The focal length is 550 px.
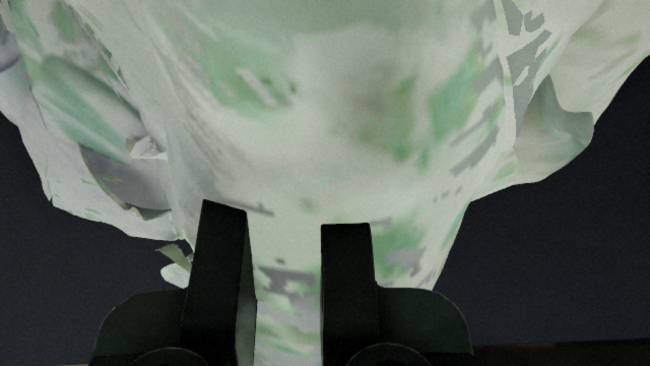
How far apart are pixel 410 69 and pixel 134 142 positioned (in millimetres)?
82

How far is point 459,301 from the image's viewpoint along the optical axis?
22.1cm

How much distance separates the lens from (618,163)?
0.17 m

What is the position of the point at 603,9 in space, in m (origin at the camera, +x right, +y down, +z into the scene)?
(0.046, -0.029, 0.090)

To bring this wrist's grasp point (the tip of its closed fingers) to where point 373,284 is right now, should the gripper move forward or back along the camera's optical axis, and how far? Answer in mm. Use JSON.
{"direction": "back", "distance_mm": 28}

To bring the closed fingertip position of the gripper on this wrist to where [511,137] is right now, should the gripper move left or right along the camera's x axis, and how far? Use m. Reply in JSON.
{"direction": "right", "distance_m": 0.040}

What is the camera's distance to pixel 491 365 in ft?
0.89

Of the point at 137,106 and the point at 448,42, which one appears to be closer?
the point at 448,42

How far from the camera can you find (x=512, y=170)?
0.13m

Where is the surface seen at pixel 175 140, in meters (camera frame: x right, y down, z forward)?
(-0.024, -0.007, 0.086)

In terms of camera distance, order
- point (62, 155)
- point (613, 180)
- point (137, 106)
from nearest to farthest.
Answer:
point (137, 106), point (62, 155), point (613, 180)

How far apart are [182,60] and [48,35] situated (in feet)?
0.18

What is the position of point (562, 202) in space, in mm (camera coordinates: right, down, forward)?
(80, 7, 184)

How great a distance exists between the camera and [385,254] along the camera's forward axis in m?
0.09

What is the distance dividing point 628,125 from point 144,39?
0.14 m

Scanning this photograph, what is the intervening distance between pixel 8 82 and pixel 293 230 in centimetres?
9.4

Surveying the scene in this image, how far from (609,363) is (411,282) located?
0.23 metres

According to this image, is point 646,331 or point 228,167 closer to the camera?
point 228,167

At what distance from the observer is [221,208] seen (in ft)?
0.28

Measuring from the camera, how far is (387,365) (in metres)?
0.07

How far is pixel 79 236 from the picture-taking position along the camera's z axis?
19.5 cm

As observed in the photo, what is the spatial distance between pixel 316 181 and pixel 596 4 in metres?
0.06

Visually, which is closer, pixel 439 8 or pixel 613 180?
pixel 439 8

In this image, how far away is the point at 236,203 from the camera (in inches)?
3.32

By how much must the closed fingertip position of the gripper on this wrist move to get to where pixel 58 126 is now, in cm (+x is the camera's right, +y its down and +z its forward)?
(-5.9, -1.8, 3.1)

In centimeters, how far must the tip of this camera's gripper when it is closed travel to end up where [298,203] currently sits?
2.2

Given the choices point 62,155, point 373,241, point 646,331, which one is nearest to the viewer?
point 373,241
